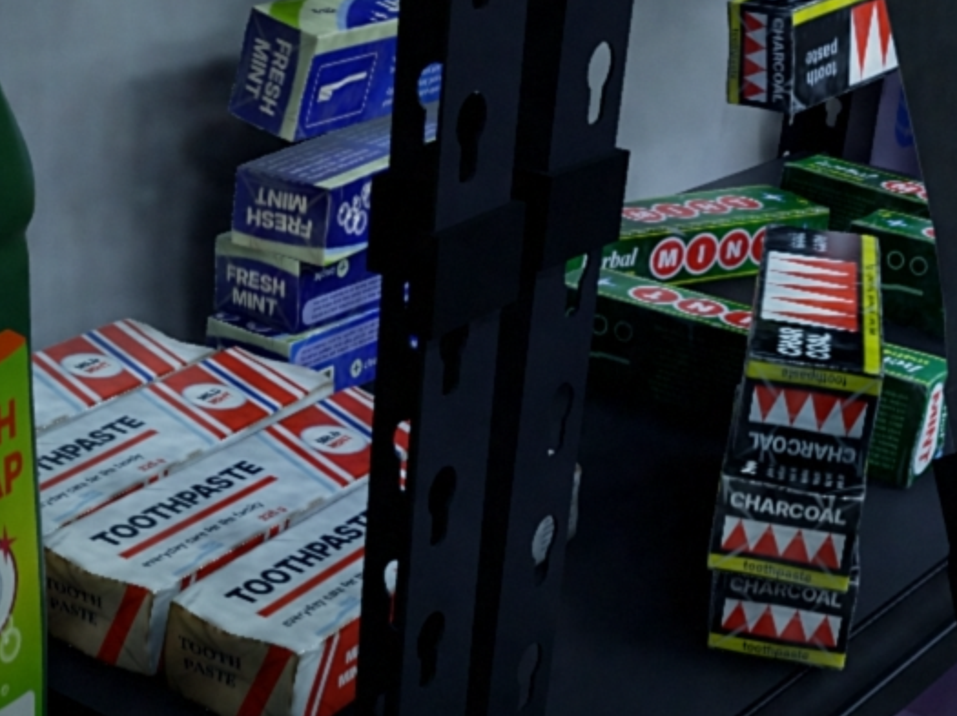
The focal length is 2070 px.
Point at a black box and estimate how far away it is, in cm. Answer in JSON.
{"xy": [839, 277], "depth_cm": 78.8}
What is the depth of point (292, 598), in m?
0.678
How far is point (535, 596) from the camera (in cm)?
55.4
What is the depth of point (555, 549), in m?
0.556
